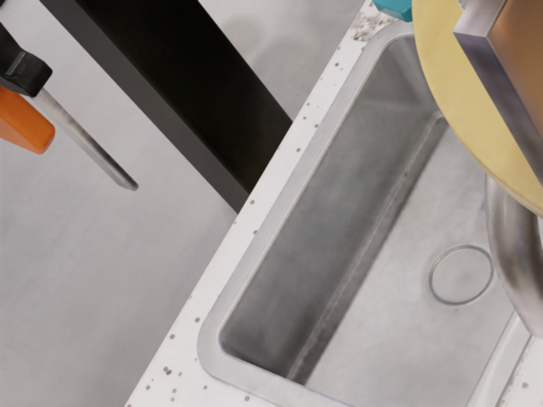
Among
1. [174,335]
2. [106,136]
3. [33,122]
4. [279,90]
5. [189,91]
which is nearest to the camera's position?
[174,335]

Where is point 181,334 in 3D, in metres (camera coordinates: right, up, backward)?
(-0.052, -0.075, -0.716)

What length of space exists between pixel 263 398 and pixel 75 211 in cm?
105.5

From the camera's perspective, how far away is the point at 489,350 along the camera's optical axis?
69.4 centimetres

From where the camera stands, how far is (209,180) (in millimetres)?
1080

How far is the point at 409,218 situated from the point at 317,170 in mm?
74

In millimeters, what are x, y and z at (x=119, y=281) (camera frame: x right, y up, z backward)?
(-192, -99, -1571)

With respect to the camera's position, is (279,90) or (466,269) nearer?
(466,269)

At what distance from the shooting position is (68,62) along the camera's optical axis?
1.86 meters

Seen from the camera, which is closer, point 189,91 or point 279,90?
point 189,91

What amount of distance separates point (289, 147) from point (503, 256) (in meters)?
0.33

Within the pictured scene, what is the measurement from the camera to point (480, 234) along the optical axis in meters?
0.74

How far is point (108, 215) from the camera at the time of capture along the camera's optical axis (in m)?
1.65

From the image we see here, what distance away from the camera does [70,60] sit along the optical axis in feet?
6.12

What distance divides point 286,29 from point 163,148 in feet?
0.76

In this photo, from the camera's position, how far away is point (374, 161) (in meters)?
0.77

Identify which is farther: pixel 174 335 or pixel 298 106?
pixel 298 106

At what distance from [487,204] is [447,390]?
10.93 inches

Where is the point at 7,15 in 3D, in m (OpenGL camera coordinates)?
(-0.425, 0.304, -2.008)

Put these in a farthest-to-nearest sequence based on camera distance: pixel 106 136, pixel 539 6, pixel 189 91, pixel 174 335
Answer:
pixel 106 136
pixel 189 91
pixel 174 335
pixel 539 6

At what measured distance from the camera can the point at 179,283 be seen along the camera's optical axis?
1522mm

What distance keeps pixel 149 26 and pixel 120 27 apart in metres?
0.03

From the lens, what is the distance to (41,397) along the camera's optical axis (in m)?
1.53
